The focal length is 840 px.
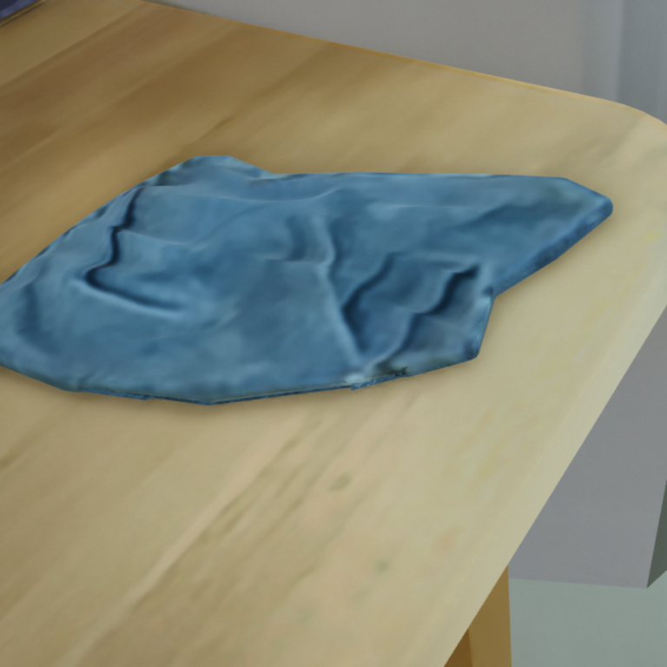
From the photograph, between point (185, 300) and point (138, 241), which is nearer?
point (185, 300)

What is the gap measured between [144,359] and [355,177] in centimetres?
10.8

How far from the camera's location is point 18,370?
11.23 inches

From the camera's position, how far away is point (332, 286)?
10.70 inches

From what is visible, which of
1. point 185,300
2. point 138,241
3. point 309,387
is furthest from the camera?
point 138,241

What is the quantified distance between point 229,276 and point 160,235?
4.9 cm

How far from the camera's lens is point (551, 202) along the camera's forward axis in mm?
298

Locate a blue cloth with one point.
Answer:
(188, 316)

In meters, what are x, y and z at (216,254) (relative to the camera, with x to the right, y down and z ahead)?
(-0.041, -0.028, 0.291)

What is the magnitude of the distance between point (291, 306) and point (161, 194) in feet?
0.304

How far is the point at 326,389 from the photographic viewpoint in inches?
10.16

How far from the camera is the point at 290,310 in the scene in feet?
0.877

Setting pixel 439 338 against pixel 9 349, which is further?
pixel 9 349

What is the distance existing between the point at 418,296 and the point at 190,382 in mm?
77

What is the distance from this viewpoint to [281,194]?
1.076ft

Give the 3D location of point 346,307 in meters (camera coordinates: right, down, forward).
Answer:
(0.004, -0.008, 0.266)

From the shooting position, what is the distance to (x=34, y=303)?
0.299 m

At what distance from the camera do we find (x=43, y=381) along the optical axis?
0.920ft
